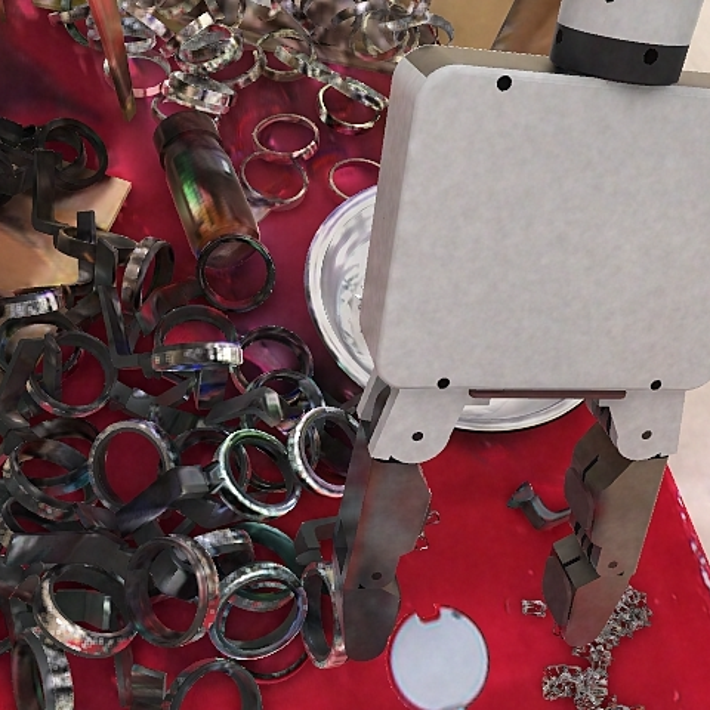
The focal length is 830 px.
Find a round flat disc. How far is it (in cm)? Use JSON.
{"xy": [431, 651], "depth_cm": 46.9}
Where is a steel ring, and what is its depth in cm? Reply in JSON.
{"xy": [298, 159], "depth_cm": 82.2}
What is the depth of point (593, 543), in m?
0.404
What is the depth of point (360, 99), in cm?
85.3
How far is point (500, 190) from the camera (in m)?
0.296
